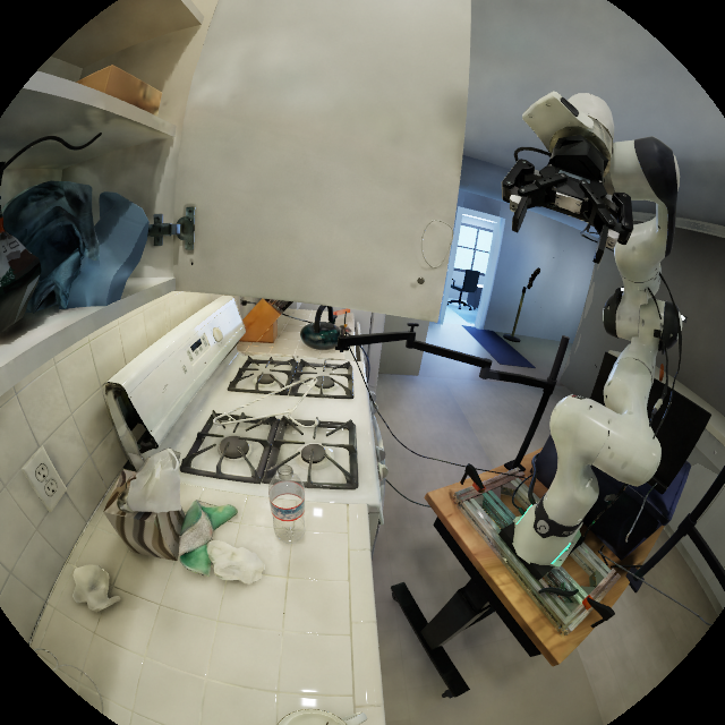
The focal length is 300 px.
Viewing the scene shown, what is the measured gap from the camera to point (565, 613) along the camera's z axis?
1.272ft

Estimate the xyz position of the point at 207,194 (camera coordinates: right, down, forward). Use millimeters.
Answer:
(-206, -224, 321)

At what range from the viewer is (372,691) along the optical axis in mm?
254

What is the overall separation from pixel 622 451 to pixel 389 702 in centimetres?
126.6

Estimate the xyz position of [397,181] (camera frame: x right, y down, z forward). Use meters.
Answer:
(0.039, -0.203, 0.295)

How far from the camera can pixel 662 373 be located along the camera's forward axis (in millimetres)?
414

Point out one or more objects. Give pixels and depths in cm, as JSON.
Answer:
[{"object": "striped tissue box", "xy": [151, 531], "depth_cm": 36.4}, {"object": "cabinet door", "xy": [367, 216], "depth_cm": 31.6}, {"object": "blue cloth", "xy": [120, 231], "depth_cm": 26.2}, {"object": "crumpled white tissue", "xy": [237, 565], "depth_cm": 42.0}, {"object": "clear plastic bottle", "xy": [286, 491], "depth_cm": 43.3}]

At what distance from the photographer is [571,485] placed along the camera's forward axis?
0.449 m

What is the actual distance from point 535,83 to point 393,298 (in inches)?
63.69

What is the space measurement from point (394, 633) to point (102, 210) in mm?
1641

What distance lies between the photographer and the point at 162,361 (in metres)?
0.632

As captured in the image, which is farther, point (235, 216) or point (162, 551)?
point (162, 551)

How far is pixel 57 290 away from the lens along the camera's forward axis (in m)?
0.196

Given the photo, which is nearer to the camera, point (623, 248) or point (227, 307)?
point (623, 248)

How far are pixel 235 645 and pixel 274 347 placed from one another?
1.182m

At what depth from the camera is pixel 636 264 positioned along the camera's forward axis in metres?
0.395

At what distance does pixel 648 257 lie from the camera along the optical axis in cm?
36.0

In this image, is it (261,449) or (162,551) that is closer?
(162,551)
